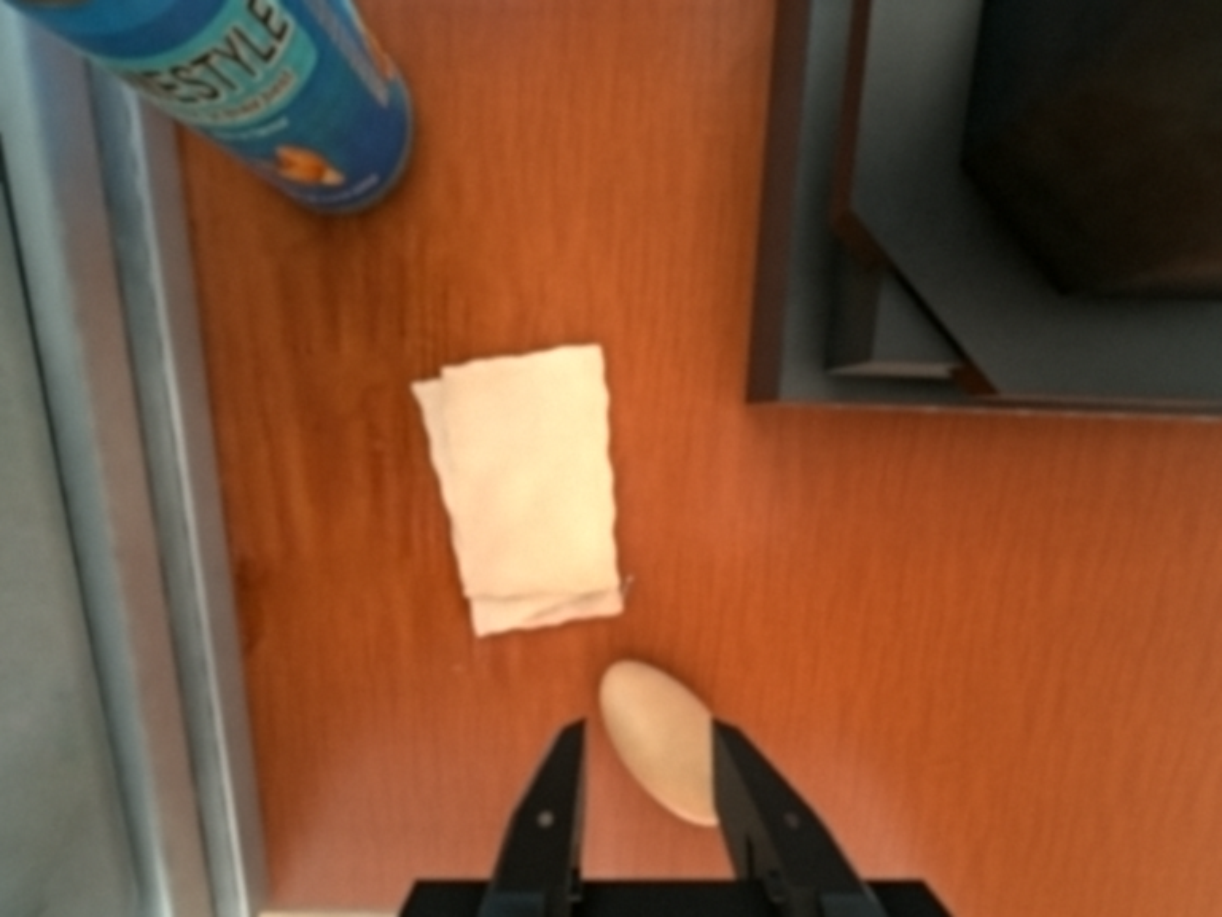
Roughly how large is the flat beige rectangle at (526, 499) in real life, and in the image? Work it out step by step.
Real size: about 12.0 cm
Endpoints: (505, 358), (546, 623)
Apparent size = sqrt((546 - 505)^2 + (623 - 358)^2) = 268 px
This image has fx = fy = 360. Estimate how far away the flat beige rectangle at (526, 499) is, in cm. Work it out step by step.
Depth = focal length * real size / apparent size = 360 * 12.0 / 268 = 16.1 cm
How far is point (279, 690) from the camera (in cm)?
17.5
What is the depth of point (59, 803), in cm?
11.9
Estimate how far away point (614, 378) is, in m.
0.15
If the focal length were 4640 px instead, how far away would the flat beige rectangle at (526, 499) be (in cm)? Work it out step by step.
Depth = focal length * real size / apparent size = 4640 * 12.0 / 268 = 207.8 cm
